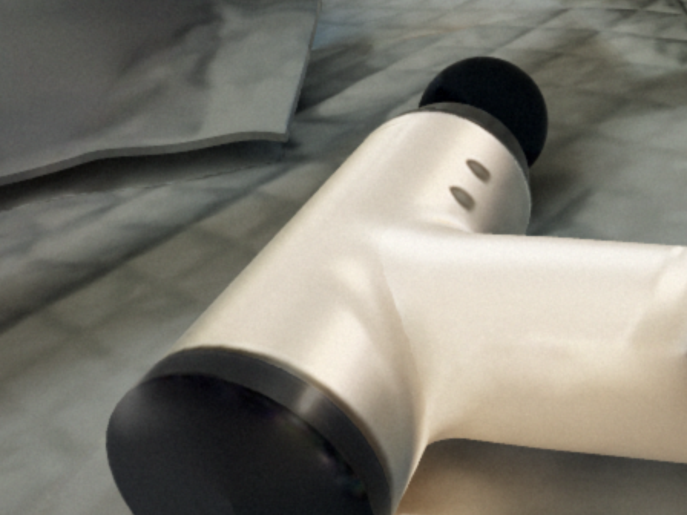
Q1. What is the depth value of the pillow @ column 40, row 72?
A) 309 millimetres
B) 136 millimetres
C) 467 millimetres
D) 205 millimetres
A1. C

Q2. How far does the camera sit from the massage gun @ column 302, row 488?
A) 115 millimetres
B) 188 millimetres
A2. B

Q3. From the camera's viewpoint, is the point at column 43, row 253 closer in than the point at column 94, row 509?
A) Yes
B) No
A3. B

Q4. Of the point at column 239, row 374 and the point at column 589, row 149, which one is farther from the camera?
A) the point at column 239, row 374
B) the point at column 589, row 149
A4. B

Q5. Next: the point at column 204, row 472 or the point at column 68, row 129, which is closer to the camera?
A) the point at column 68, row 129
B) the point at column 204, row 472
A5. B

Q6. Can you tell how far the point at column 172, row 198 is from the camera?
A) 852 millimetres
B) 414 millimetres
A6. B

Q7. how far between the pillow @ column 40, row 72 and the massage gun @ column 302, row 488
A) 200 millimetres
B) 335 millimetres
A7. B

